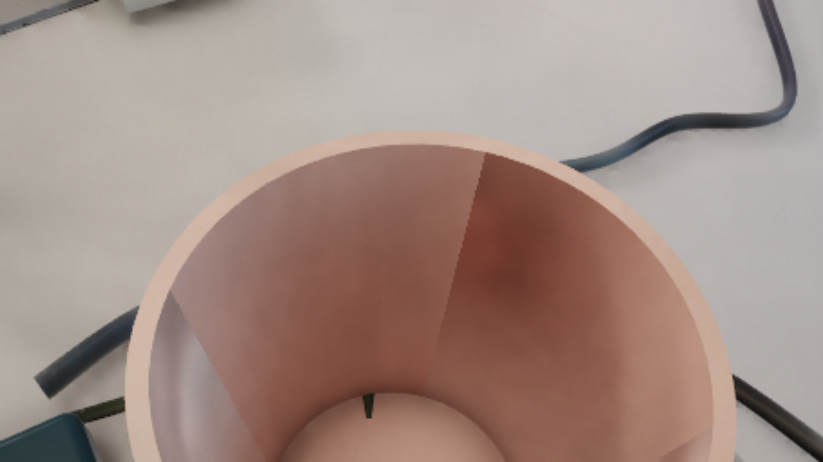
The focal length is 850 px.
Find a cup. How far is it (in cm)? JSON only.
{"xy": [559, 419], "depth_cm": 14.9}
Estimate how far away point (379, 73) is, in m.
0.230
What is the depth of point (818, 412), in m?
0.185
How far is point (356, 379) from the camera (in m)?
0.173
